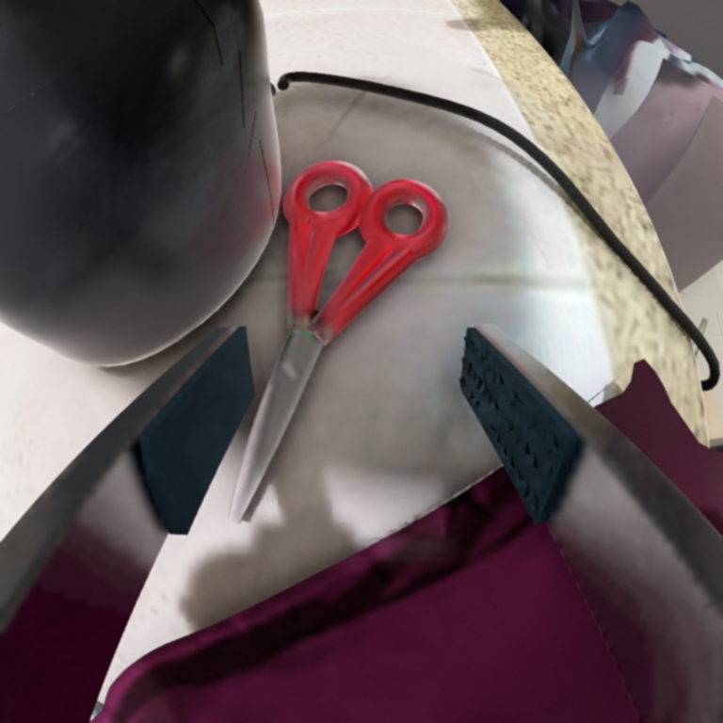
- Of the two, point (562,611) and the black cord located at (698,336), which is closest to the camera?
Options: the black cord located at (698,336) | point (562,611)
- point (562,611)
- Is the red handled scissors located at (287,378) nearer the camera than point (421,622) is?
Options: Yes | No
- No
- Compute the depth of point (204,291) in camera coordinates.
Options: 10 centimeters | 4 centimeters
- 10 centimeters
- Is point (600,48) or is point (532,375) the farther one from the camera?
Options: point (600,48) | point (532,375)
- point (600,48)
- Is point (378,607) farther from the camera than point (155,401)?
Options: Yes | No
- Yes
